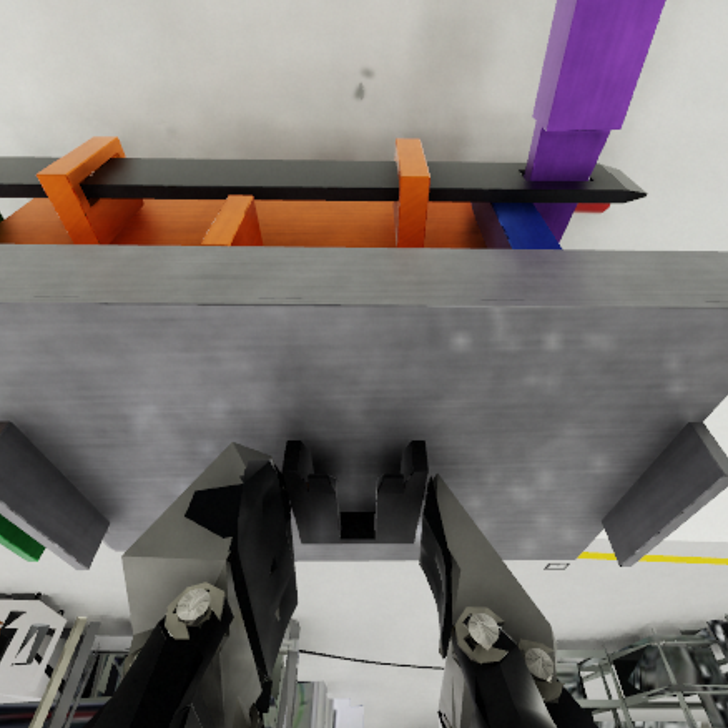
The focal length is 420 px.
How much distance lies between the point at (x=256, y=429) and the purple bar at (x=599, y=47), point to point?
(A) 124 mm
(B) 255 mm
A
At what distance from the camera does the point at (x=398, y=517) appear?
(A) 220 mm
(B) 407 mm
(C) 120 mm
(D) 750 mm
C
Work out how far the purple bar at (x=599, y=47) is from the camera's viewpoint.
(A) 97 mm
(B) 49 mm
A
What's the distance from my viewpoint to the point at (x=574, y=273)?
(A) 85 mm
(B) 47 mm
A
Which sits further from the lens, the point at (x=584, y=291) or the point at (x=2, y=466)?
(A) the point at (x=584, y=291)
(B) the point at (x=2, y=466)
B
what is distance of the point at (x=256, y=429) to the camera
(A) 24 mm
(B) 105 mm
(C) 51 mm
B
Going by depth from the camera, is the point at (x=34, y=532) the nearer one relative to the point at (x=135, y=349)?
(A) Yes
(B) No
B
